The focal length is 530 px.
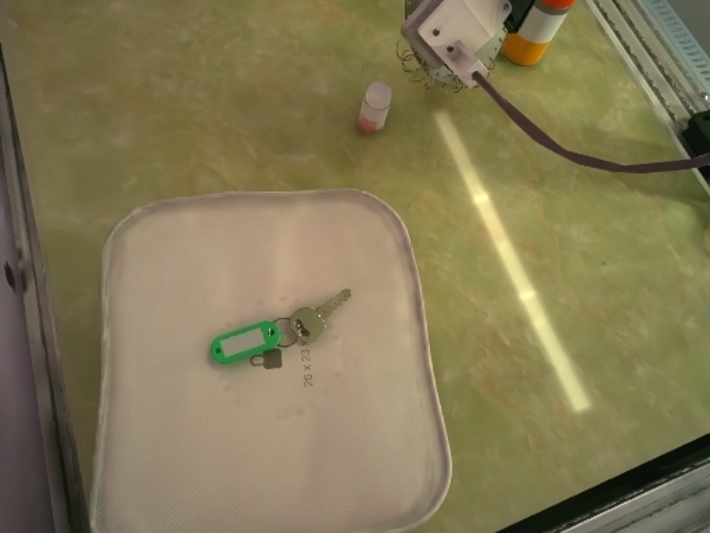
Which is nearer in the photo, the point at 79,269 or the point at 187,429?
the point at 187,429

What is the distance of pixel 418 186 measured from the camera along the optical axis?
566 millimetres

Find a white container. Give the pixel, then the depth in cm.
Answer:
(226,458), 34.9 cm

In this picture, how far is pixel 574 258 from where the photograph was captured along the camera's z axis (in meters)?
0.559

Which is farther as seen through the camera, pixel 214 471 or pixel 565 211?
pixel 565 211

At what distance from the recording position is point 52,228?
48.8cm

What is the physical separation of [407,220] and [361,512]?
0.959 ft

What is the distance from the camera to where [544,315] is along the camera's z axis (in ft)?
1.730

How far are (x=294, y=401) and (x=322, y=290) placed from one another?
3.35 inches

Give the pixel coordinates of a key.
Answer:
(226, 343)

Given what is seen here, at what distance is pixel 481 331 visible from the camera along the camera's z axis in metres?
0.511

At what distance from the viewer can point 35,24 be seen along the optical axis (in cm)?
57.6

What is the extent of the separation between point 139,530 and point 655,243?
559 millimetres

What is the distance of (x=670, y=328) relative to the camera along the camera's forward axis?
54.3cm

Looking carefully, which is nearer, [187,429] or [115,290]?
[187,429]

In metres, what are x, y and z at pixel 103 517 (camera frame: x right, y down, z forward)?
(-0.155, 0.154, 0.328)

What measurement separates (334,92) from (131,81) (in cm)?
21.8

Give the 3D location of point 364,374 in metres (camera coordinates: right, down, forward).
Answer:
(0.007, 0.078, 0.384)

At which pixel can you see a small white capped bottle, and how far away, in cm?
[369, 120], 56.3 cm

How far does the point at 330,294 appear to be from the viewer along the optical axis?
40.5 cm

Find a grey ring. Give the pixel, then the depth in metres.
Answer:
(420, 60), 0.525 metres
